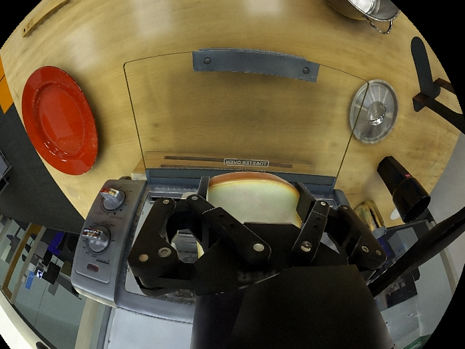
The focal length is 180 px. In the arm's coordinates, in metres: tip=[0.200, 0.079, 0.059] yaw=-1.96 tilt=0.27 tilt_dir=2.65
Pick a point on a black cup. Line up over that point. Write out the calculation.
Black cup: pixel (404, 186)
Where the gripper would land: (247, 149)
Gap right in the picture ~ 0.295 m
Gap up in the picture ~ -0.007 m
Picture right, in the arm's axes = (cos(yaw), sin(yaw)) = (cos(-1.96), sin(-1.96)) = (-0.379, -0.925)
Picture up, in the arm's axes = (-sin(yaw), cos(yaw)) = (0.925, -0.379)
Move = gap right * picture right + gap up * picture up = 0.295 * (-0.379, -0.925) + (-0.007) * (0.925, -0.379) = (-0.118, -0.270) m
New position = tip + move = (0.200, 0.079) + (-0.118, -0.270) = (0.082, -0.191) m
Length of the move = sqrt((-0.118)**2 + (-0.270)**2) = 0.295 m
Lined up to begin with (within 0.02 m)? 0.295 >= 0.02, so no
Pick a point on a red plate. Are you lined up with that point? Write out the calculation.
Red plate: pixel (59, 121)
Where the gripper would land: (247, 149)
Gap right in the picture ~ -0.374 m
Gap up in the picture ~ 0.037 m
Picture right, in the arm's axes = (cos(yaw), sin(yaw)) = (cos(-1.96), sin(-1.96)) = (-0.379, -0.925)
Picture up, in the arm's axes = (-sin(yaw), cos(yaw)) = (0.925, -0.379)
Move = gap right * picture right + gap up * picture up = -0.374 * (-0.379, -0.925) + 0.037 * (0.925, -0.379) = (0.176, 0.332) m
New position = tip + move = (0.200, 0.079) + (0.176, 0.332) = (0.376, 0.411) m
Length of the move = sqrt(0.176**2 + 0.332**2) = 0.376 m
Lined up (within 0.02 m)? 0.376 >= 0.02, so no
